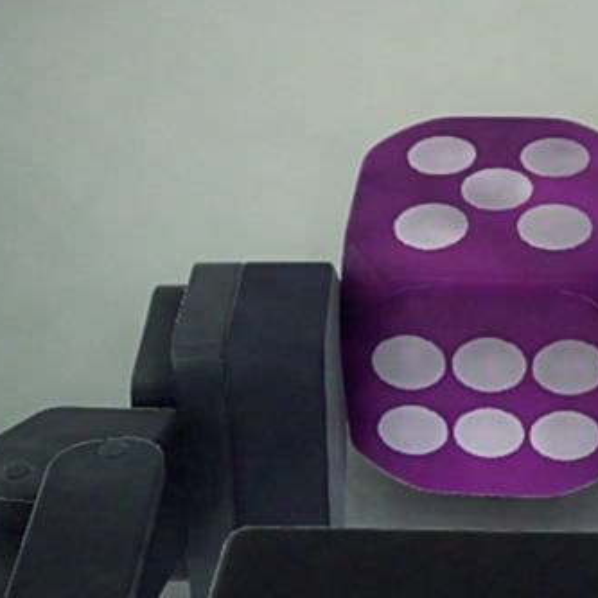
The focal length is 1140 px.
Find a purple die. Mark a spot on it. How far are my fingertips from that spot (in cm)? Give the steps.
Where the fingertips would meet: at (485, 351), depth ≈ 14.8 cm
Purple die: at (509, 325), depth ≈ 12.9 cm
Ahead = object depth - fingertip depth = 12.9 - 14.8 = -1.9 cm
Right of the fingertips ≈ 0.2 cm
Down from the fingertips ≈ -0.5 cm
Straight-line distance = sqrt(ahead^2 + right^2 + down^2) = sqrt((-1.9)^2 + 0.2^2 + (-0.5)^2) = 2.0 cm
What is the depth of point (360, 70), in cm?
23.4
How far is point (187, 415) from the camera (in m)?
0.115
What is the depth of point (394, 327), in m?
0.130
